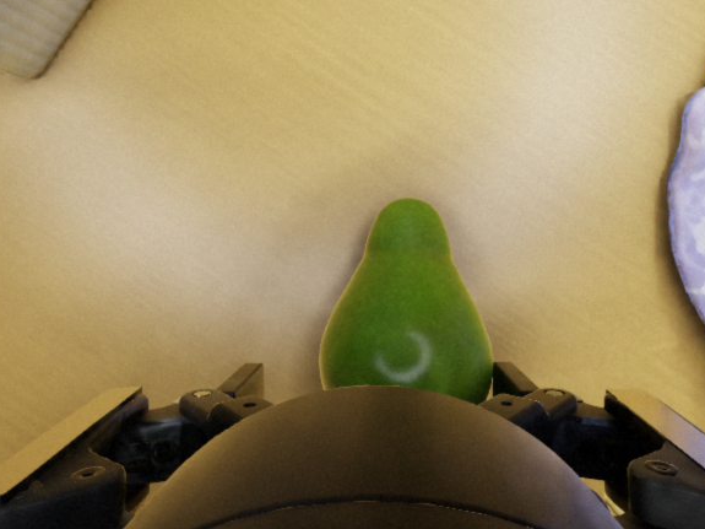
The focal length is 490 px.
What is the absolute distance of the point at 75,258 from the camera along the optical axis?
232 mm

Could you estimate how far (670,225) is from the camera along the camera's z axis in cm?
20.5

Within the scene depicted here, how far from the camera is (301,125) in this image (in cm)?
22.0

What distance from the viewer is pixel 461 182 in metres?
0.22

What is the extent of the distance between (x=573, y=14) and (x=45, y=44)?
23.4 centimetres

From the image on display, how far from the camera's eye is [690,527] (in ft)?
0.27

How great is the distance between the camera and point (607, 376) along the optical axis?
0.724 feet

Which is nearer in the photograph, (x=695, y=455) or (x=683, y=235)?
(x=695, y=455)

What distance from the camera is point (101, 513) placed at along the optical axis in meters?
0.09

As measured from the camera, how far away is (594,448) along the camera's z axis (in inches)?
5.19

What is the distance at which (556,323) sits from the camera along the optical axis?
220 millimetres

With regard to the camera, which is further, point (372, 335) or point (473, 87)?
point (473, 87)

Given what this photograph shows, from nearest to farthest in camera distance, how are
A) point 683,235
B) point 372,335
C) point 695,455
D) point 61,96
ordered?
1. point 695,455
2. point 372,335
3. point 683,235
4. point 61,96

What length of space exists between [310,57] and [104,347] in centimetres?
16.4

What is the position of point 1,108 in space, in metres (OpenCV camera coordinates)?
(-0.160, -0.072, 0.229)

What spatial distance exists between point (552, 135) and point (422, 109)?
6.0 cm

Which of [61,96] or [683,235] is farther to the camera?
[61,96]

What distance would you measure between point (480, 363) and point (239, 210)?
127 mm

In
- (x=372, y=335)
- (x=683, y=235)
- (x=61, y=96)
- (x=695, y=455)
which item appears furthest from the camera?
(x=61, y=96)

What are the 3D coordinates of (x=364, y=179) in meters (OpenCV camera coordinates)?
(0.006, -0.039, 0.220)

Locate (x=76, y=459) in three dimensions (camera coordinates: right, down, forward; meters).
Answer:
(-0.054, 0.038, 0.102)

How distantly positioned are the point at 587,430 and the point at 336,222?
0.436 feet

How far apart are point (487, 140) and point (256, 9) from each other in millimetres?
121
